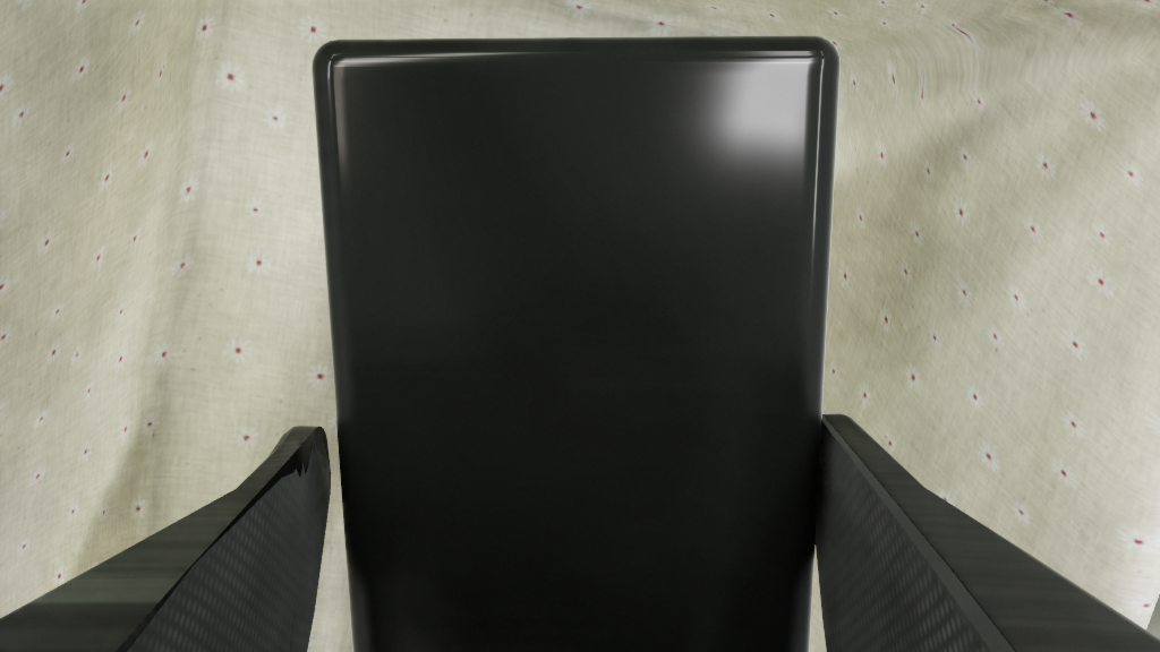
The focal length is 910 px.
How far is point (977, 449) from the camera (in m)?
0.226
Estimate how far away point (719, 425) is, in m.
0.135
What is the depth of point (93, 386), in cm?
25.7
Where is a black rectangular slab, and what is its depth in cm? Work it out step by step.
Position in the image: (627, 293)
Endpoints: (330, 343), (825, 343)
Size in the image = 825 - 330 = 495 px
Real size ≈ 7.2 cm
Distance = focal length × real size / size in the image = 910 × 7.2 / 495 = 13.2 cm
